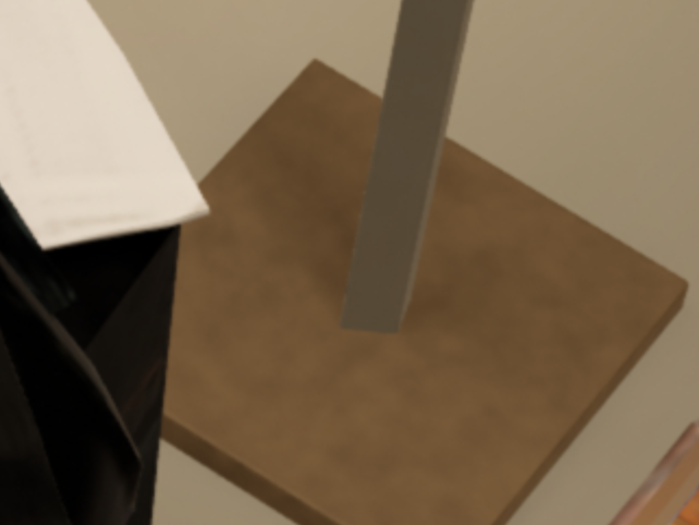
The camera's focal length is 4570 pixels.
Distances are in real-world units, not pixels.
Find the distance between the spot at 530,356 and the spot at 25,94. 0.58 m
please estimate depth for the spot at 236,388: 1.74 m
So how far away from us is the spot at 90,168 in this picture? 1.20 m
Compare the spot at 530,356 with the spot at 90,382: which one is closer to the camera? the spot at 90,382
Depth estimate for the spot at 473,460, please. 1.73 m
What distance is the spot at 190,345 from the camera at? 1.75 m
